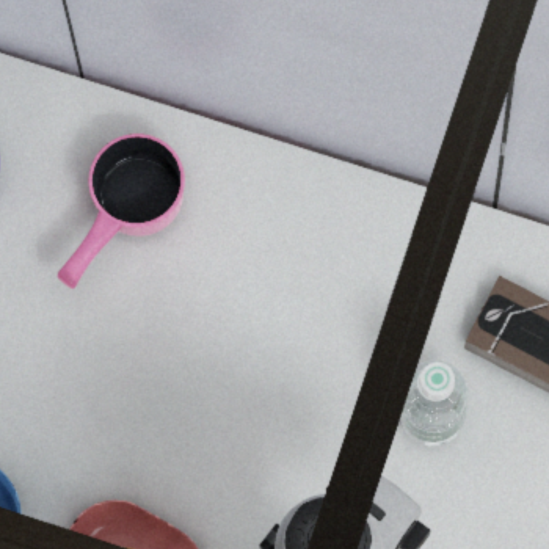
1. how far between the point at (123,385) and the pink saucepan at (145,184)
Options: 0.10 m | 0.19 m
0.19 m
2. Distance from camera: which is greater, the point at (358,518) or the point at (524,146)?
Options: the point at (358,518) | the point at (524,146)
the point at (524,146)
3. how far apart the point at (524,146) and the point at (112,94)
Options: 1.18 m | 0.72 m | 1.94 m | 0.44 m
0.44 m
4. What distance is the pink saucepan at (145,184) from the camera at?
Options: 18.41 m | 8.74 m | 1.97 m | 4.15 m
4.15 m
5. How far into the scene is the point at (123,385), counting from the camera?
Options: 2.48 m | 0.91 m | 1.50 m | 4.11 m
4.11 m
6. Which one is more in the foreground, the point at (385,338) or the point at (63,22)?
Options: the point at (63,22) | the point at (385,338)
the point at (385,338)
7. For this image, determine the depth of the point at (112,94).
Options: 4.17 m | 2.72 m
4.17 m
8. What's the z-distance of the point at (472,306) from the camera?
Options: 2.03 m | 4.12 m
4.12 m
